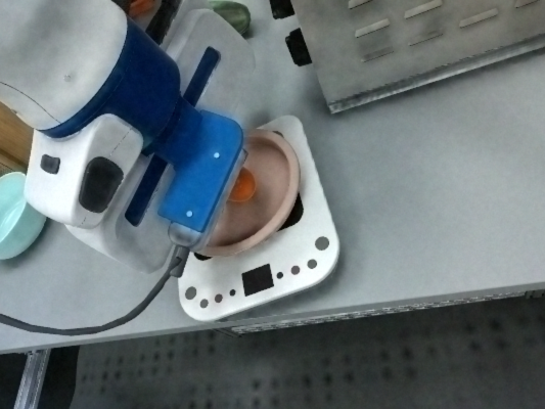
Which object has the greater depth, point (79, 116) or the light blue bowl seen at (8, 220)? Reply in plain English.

Between point (79, 116) and the light blue bowl seen at (8, 220), the one lying at greater depth is the light blue bowl seen at (8, 220).

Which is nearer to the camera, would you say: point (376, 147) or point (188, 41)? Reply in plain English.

In this photo, of point (376, 147) and point (188, 41), the one closer to the camera is point (188, 41).

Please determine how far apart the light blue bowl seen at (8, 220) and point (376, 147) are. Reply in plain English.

The straight-line distance between the light blue bowl seen at (8, 220) and point (376, 147) is 0.535 m.

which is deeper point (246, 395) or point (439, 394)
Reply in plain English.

Checking point (246, 395) against point (439, 394), the farther from the camera turns out to be point (246, 395).

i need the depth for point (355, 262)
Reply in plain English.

The estimated depth of point (355, 262) from the camera is 0.345 m.

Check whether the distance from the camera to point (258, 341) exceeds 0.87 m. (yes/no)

Yes.

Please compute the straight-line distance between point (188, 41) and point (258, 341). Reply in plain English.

The direct distance between point (188, 41) and point (258, 341) works out to 1.132 m.

